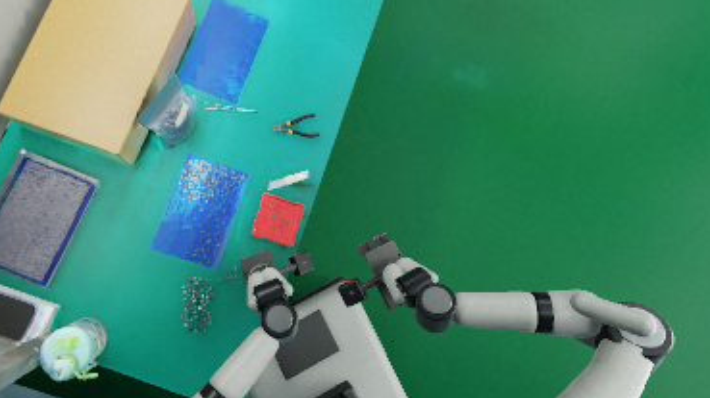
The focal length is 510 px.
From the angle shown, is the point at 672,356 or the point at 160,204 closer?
the point at 160,204

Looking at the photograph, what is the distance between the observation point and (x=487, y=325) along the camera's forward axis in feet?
2.766

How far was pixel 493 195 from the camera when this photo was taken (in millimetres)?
2133

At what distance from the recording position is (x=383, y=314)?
198.7cm

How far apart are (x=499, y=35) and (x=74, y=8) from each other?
1739 mm

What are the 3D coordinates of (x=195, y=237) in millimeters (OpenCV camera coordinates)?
(-361, 85, 1130)

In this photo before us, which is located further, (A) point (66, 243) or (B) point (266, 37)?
(B) point (266, 37)

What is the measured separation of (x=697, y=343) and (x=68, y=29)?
2.531 meters

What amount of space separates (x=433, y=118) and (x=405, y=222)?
0.441 meters

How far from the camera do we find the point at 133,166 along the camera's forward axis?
43.73 inches

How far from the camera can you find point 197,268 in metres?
1.127

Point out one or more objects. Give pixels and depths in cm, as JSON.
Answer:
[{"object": "blue sheet", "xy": [176, 229], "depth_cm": 112.1}, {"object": "brown cardboard box", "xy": [101, 81], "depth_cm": 96.7}]

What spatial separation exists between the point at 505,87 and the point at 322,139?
48.89 inches

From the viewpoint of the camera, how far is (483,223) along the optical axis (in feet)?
6.932

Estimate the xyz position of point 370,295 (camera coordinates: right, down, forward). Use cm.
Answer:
(5.0, 35.7, 198.1)

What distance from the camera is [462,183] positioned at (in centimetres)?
210.7

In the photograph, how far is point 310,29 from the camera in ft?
4.049
